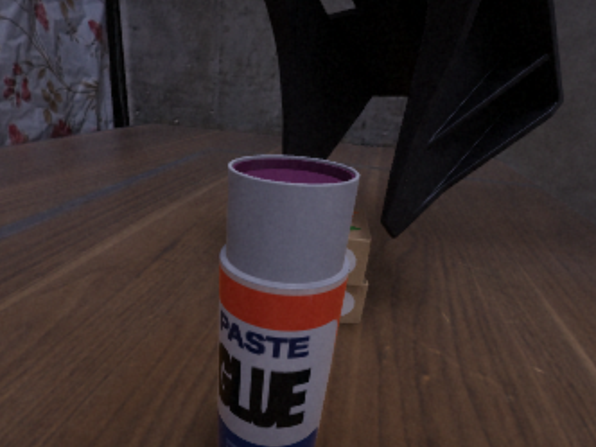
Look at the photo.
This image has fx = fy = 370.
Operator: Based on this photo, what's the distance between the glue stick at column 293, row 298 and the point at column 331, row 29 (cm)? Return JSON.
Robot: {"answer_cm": 18.3}
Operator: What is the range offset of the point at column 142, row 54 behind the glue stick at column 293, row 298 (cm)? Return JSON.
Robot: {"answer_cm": 78.4}
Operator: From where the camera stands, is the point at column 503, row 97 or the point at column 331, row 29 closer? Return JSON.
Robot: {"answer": "point at column 503, row 97"}
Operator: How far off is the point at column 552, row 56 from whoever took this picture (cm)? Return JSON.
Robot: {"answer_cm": 14.8}
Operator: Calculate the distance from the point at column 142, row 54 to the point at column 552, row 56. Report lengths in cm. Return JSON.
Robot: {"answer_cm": 88.6}
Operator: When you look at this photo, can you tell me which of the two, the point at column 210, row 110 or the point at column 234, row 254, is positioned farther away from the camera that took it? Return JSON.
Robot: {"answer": "point at column 210, row 110"}
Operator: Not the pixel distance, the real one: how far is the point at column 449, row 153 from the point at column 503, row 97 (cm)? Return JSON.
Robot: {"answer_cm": 3.2}
